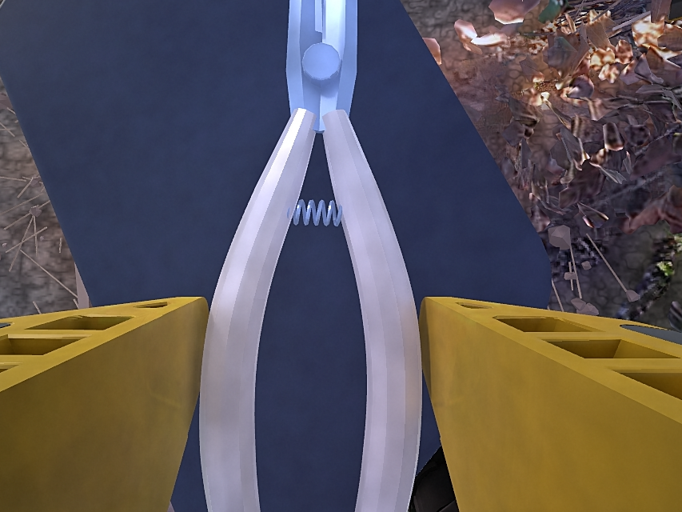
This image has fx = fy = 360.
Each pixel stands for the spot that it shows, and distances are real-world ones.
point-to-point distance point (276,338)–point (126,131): 10.7 cm.
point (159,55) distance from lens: 14.8 cm.
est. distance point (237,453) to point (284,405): 6.1 cm.
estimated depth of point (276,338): 13.5 cm.
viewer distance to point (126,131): 14.5 cm.
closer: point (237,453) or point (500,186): Point (237,453).
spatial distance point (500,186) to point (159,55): 14.9 cm.
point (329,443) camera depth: 13.1 cm.
